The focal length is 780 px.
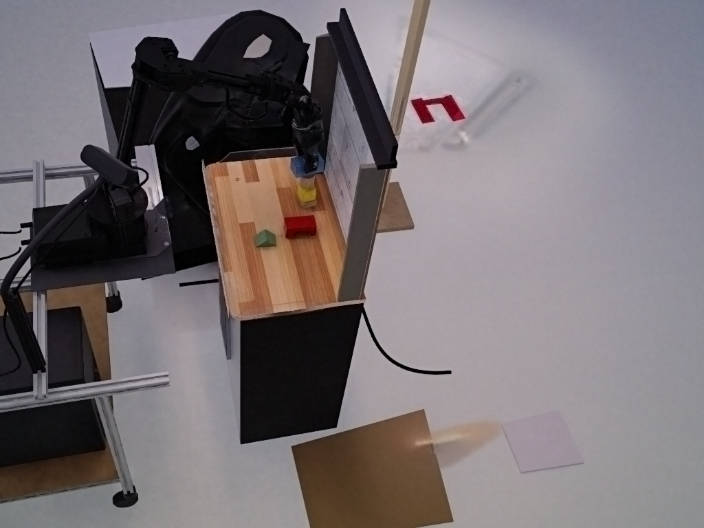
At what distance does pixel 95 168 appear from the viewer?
1.098 meters

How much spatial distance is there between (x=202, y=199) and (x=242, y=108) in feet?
0.873

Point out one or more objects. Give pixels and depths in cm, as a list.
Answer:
- red arch block [292,228]: 151.2 cm

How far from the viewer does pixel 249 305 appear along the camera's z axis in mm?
1426

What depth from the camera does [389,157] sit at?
117.4 centimetres

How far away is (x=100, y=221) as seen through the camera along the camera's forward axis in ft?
4.422

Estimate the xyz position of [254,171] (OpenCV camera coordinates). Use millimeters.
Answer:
(-205, -194, 1634)

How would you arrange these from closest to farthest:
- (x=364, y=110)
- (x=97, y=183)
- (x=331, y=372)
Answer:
(x=97, y=183)
(x=364, y=110)
(x=331, y=372)

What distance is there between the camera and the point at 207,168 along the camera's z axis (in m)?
1.624

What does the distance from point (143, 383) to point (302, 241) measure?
41.3cm

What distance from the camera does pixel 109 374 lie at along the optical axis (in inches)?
67.51

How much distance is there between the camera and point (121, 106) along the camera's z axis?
178.5cm

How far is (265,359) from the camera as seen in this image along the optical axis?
61.05 inches

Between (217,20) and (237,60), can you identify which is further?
(217,20)

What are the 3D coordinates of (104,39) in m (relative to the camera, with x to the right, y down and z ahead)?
(-0.607, -0.552, 1.917)

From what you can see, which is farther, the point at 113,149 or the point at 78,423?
the point at 113,149

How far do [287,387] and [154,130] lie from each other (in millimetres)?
637

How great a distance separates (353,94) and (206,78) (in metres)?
0.237
